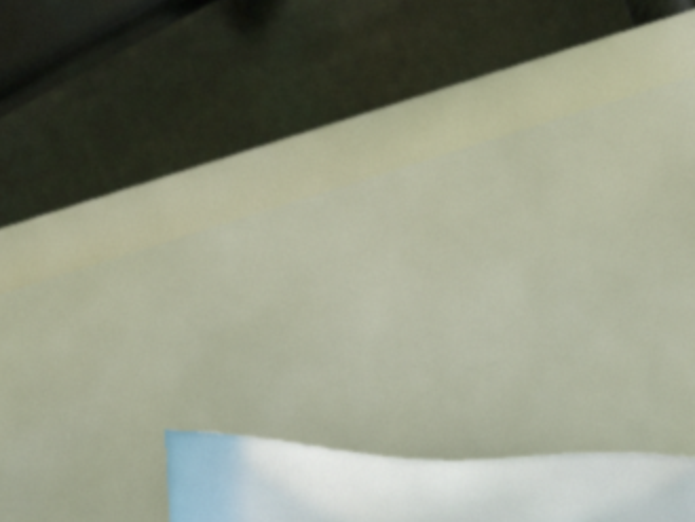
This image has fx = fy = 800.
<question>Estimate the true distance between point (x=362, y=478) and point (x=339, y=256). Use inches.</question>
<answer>~3.4 inches.</answer>
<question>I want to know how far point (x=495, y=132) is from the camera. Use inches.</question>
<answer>~6.3 inches.</answer>
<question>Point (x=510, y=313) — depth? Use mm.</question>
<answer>~154 millimeters.</answer>
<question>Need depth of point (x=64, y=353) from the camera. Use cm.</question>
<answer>~17.3 centimeters.</answer>
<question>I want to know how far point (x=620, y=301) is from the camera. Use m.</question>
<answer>~0.150 meters.</answer>
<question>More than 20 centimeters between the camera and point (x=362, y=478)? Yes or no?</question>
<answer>No.</answer>
